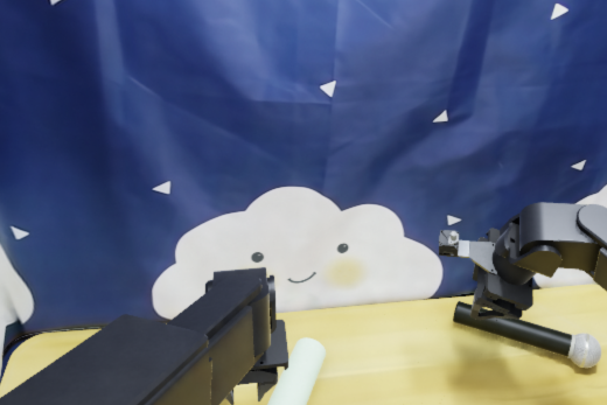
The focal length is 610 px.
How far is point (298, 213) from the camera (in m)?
0.882
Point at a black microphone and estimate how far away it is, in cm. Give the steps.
Location: (530, 334)
Edges: (456, 305), (600, 356)
Apparent size = sqrt((600 - 456)**2 + (356 - 305)**2) = 153 px
True size ~ 22.8 cm
Distance = focal length * true size / apparent size = 610 * 22.8 / 153 = 90.9 cm
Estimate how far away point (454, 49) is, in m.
0.789
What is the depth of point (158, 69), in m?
0.739
